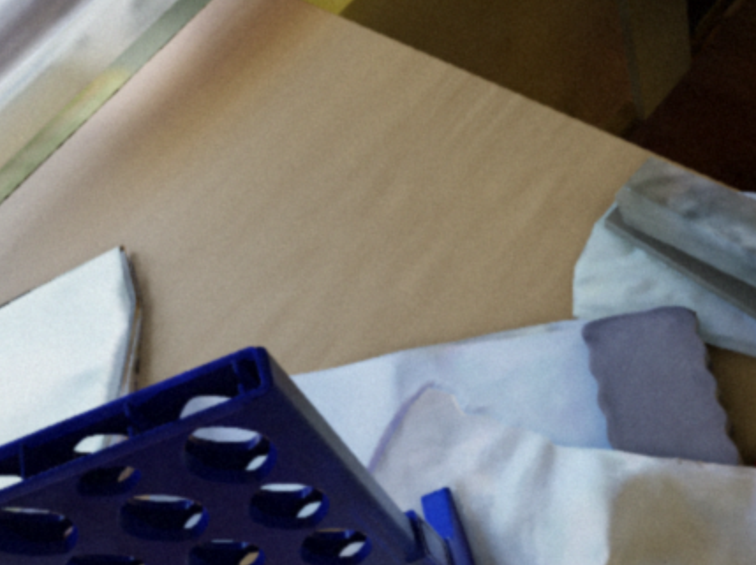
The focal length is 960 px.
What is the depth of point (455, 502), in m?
0.484
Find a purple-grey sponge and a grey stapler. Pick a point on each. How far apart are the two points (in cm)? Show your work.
Purple-grey sponge: at (638, 372), depth: about 47.0 cm
Grey stapler: at (663, 203), depth: about 48.4 cm
Offset in the image plane: about 8.5 cm
Depth offset = 48.4 - 47.0 = 1.4 cm
Distance = sqrt(offset in the image plane^2 + depth offset^2) = sqrt(8.5^2 + 1.4^2) = 8.6 cm
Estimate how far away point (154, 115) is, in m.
0.734
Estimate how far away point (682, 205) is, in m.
0.479
